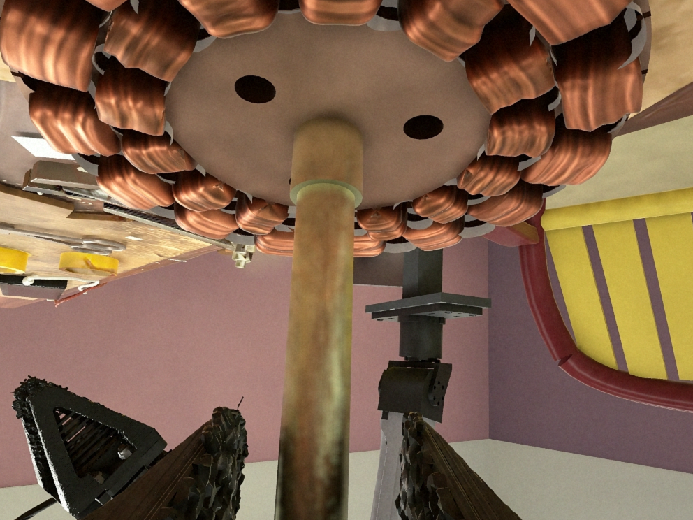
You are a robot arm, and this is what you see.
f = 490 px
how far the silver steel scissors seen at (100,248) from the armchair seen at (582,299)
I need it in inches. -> I get 25.5 in.
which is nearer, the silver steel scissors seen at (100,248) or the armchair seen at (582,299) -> The silver steel scissors, I think.
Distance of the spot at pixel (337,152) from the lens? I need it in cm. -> Somewhere near 10.7 cm.
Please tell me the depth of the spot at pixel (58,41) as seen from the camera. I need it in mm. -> Roughly 85 mm from the viewpoint.
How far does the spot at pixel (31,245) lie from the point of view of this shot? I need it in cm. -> It's 39.7 cm away.
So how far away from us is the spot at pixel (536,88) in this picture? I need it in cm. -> Looks like 9.2 cm.
